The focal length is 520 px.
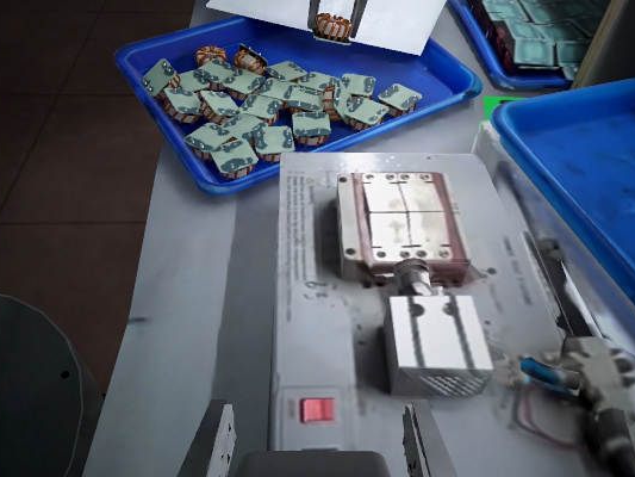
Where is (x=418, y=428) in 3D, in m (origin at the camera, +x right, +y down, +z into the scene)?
(0.028, 0.053, 0.145)

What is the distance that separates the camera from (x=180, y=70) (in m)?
0.586

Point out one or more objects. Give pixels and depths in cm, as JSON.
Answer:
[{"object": "toroid coil", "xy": [217, 137], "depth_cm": 48.9}]

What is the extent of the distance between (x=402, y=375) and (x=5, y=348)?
77.1cm

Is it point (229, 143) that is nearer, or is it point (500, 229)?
point (500, 229)

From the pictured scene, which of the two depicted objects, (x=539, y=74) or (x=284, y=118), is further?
(x=539, y=74)

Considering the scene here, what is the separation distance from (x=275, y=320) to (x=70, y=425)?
57.8 centimetres

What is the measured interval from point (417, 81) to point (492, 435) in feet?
1.380

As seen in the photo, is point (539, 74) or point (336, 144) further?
point (539, 74)

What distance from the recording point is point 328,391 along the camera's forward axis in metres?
0.288

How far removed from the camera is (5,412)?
755mm

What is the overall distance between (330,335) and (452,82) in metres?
0.381

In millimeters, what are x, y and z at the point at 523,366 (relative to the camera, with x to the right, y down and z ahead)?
(114, 71, 287)

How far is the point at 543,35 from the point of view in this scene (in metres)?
0.606

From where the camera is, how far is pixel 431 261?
32.6 cm

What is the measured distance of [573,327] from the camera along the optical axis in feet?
1.073

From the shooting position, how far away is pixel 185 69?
0.588 metres

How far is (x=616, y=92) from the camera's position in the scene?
0.460 m
